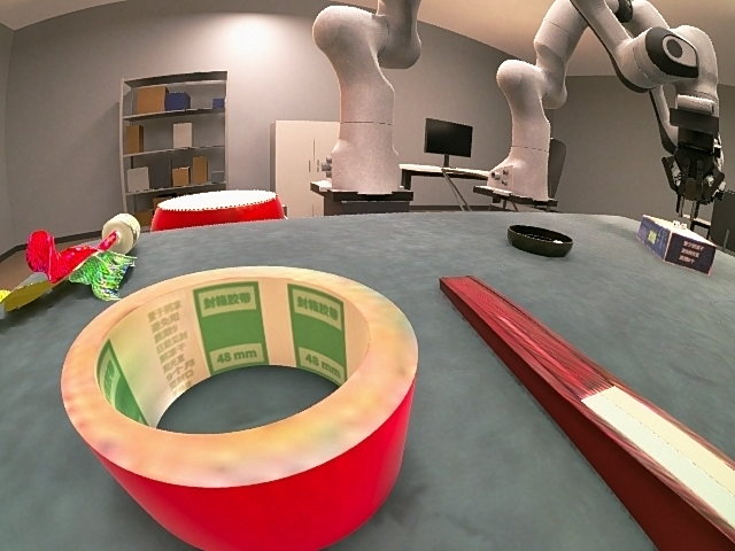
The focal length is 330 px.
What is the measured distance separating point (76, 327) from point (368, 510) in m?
0.195

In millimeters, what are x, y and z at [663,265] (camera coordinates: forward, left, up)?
(331, -420, 14)

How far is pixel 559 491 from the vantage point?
0.075 m

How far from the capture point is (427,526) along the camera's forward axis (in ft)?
0.230

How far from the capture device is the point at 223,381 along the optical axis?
123mm

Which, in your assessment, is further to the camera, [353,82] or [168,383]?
[353,82]

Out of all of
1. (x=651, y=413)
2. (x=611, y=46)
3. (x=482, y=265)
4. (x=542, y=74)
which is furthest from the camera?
(x=542, y=74)

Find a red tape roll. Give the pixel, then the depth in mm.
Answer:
[320,463], 46 mm

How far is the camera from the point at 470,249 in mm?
327

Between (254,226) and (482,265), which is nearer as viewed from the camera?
(482,265)

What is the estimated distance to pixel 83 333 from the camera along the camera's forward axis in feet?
0.230

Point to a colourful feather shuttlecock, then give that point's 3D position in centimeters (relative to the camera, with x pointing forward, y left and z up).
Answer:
(103, 271), at (19.7, 20.5, 0.3)

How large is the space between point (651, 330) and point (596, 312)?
4.7 centimetres

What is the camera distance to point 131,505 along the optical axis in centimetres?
6.2

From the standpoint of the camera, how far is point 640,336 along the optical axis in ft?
0.531

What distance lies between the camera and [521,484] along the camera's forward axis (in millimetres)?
81

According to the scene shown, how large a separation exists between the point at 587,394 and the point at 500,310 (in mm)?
78

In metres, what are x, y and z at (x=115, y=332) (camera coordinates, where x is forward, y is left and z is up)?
(0.077, 0.076, -0.017)
